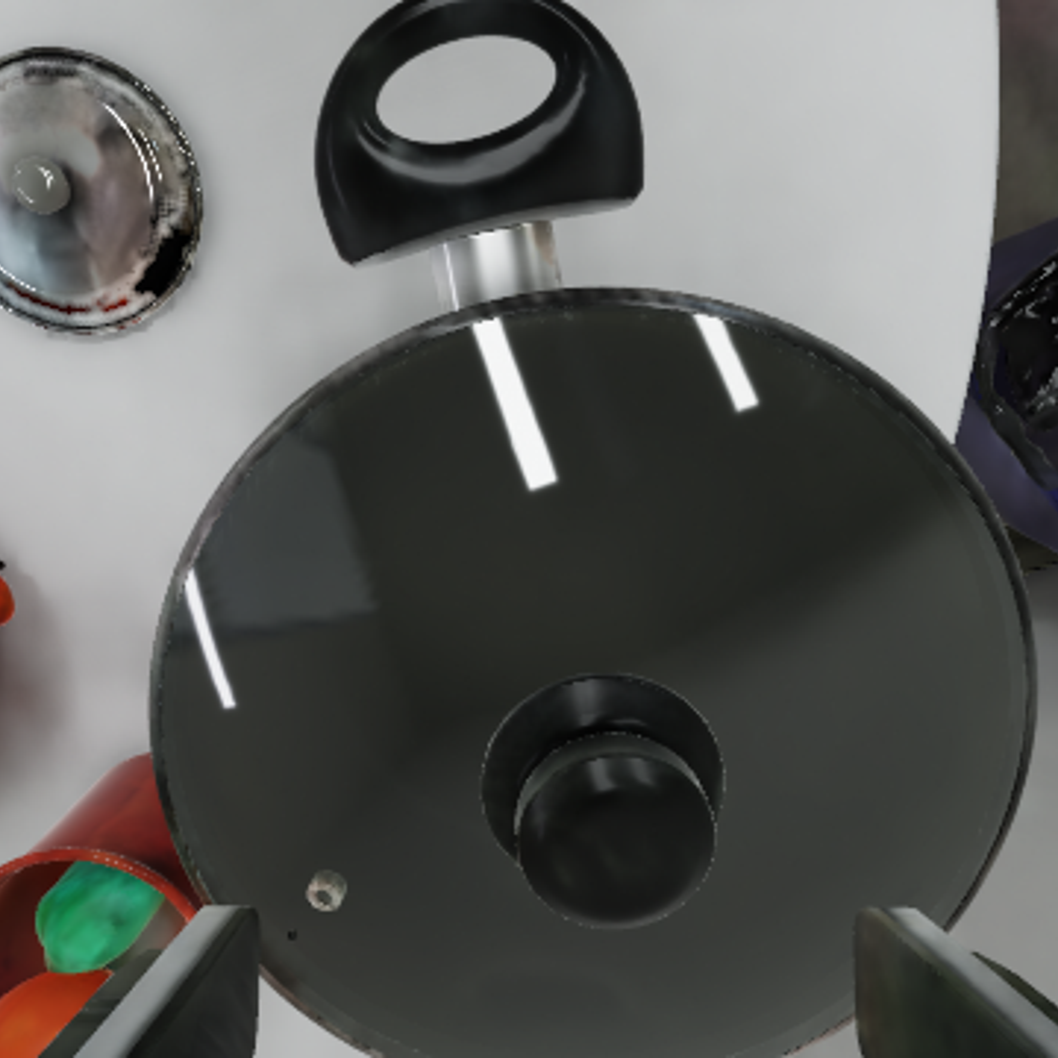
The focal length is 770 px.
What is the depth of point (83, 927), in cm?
25.1
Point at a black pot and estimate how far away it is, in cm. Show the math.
Pixel: (559, 160)
Edges: (315, 157), (643, 157)
Span in the image = 643 - 315 = 328 px
Physical span ≈ 7.9 cm
Depth = focal length · physical span / span in the image = 770 · 7.9 / 328 = 18.5 cm
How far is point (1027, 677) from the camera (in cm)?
20.7
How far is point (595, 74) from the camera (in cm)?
17.8
